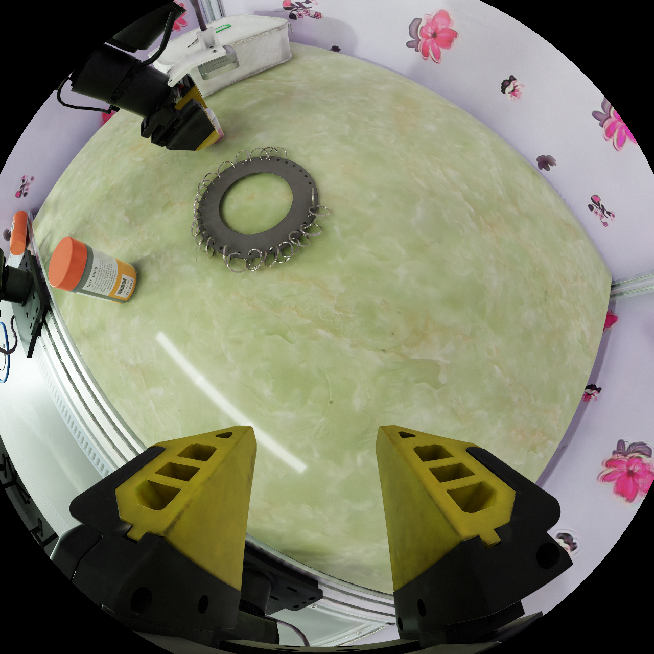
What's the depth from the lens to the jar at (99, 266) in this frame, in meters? In camera coordinates, the jar at (99, 266) has a depth of 0.17 meters.
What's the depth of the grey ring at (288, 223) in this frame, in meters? In camera coordinates, the grey ring at (288, 223) has a depth of 0.24 meters.
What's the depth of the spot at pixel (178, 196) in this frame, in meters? In camera coordinates, the spot at pixel (178, 196) has a depth of 0.25 meters.
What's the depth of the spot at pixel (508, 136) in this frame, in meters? In camera coordinates, the spot at pixel (508, 136) has a depth of 0.27 meters.
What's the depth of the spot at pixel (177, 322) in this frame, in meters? In camera coordinates, the spot at pixel (177, 322) has a depth of 0.24 meters.
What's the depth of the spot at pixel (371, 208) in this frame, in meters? In camera coordinates, the spot at pixel (371, 208) has a depth of 0.25 meters.
